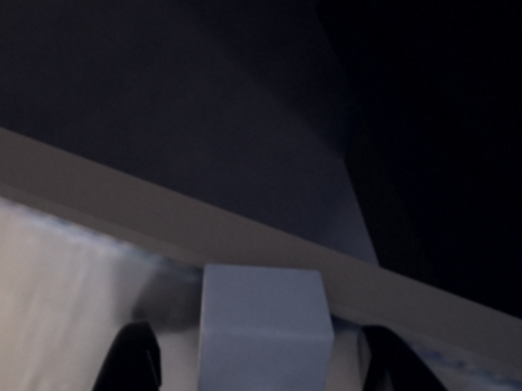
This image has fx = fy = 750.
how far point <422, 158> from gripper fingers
318 mm in a straight line.
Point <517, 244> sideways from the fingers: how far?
Approximately 127 mm to the right.
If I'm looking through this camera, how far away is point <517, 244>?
Approximately 322 mm.
